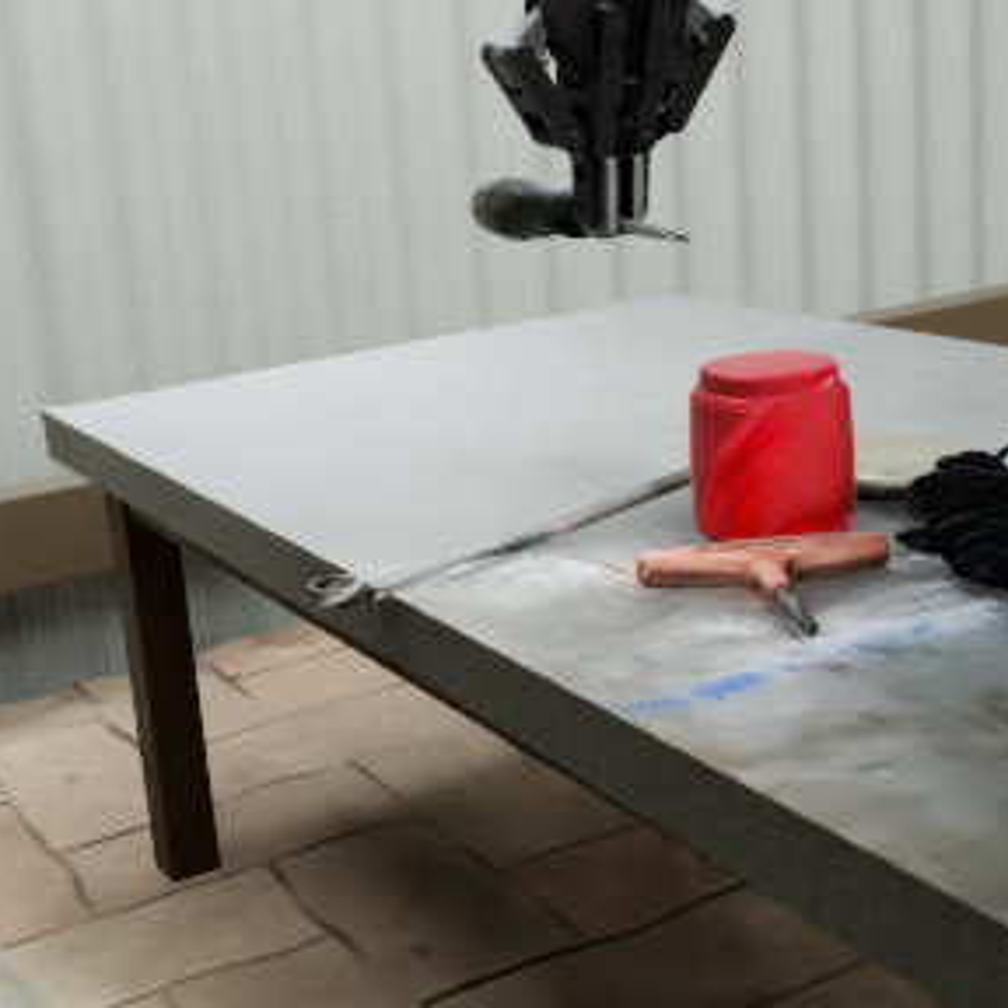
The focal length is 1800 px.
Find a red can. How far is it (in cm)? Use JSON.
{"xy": [761, 484], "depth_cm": 72.8}
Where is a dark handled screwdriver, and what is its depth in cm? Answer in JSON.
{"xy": [509, 204], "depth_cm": 90.0}
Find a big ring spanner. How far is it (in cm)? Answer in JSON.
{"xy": [330, 586], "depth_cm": 71.9}
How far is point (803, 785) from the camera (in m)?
0.517
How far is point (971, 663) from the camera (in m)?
0.597
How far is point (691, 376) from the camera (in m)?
1.078
